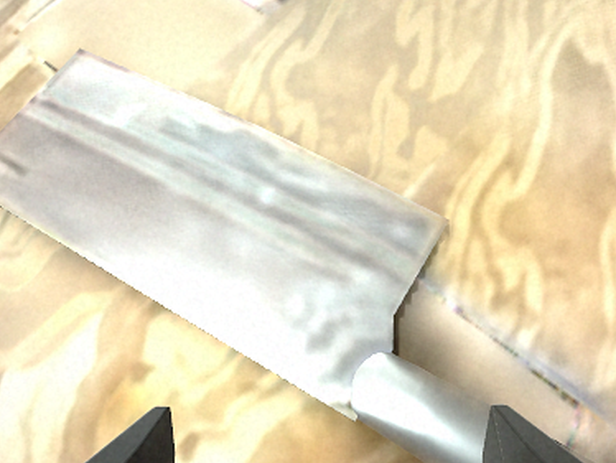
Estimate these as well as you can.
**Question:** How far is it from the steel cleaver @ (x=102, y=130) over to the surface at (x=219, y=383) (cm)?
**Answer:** They're about 13.1 cm apart.

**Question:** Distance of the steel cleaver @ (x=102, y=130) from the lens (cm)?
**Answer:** 27.5 cm.

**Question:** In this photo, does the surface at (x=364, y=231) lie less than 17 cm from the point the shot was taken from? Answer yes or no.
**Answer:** no

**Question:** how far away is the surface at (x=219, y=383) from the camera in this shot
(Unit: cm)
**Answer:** 24.0 cm or so.

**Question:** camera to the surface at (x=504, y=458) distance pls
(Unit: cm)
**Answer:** Depth: 9.7 cm.

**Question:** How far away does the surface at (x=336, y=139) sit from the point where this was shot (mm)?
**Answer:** It's roughly 271 mm from the lens.

